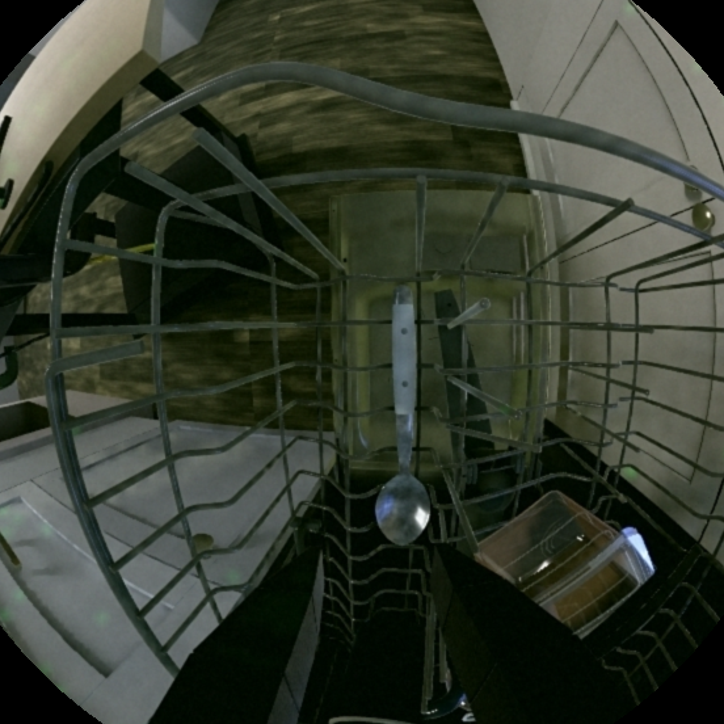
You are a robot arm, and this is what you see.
Input: Guess how far the spot at 426,171 is from the lens. I need it in inches.
Output: That's 3.7 in.
Input: Work out whether the spoon at 405,525 or the spot at 394,123 is the more distant one.
Output: Probably the spot at 394,123.
Input: How far does the camera sit from the spot at 428,438? I need it in inches.
Output: Its depth is about 22.6 in.
Input: Measure how far the spoon at 405,525 and the spot at 156,475 are from each other. I need it in inches.
Output: 21.8 in or so.
Input: Give me the depth of the spot at 276,36. I need it in inches.
Output: The camera is 29.3 in from the spot at 276,36.
